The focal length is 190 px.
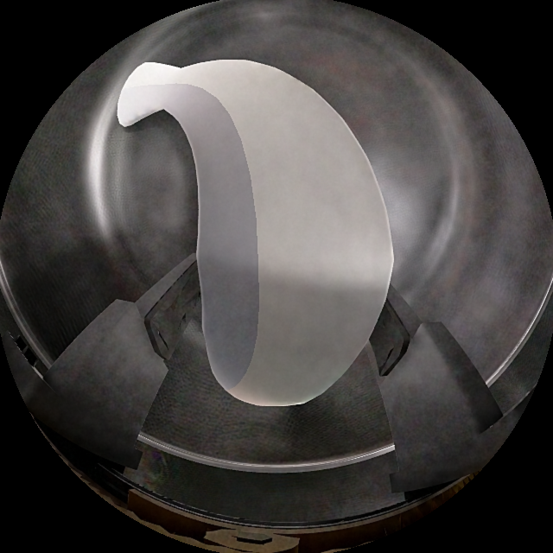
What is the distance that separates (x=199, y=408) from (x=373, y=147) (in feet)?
0.62

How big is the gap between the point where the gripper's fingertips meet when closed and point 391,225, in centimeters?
8.2

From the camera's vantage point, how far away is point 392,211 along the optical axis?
99 mm

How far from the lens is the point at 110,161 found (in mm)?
75

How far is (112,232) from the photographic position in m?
0.09

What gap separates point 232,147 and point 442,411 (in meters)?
0.07

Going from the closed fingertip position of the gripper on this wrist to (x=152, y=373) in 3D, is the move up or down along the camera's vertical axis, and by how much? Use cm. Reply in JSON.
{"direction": "down", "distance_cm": 2.5}

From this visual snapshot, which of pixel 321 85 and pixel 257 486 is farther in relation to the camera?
pixel 257 486

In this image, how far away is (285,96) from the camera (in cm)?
3.4

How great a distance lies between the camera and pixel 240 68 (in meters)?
0.03

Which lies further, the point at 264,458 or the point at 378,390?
the point at 378,390

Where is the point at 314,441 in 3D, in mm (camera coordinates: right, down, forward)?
(25, 109, 93)

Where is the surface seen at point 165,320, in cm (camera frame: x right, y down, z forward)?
(-2.9, 1.1, 4.4)

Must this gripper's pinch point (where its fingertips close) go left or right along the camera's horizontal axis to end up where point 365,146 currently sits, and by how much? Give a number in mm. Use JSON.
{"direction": "right", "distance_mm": 48}

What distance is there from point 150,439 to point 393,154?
22.2 centimetres

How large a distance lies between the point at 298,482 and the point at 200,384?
5.14 inches

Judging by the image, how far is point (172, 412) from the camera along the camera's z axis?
0.09 metres

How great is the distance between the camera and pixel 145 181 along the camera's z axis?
0.293 ft

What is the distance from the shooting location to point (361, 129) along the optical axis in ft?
0.26

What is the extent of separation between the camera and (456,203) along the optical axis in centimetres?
9.1

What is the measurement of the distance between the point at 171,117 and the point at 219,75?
63mm

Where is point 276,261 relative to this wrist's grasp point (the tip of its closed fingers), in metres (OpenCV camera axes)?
(-0.002, -0.004, -0.032)

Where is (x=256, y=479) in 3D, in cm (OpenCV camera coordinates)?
(-1.9, 18.6, 10.7)

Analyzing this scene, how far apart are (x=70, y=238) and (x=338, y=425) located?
0.21 metres
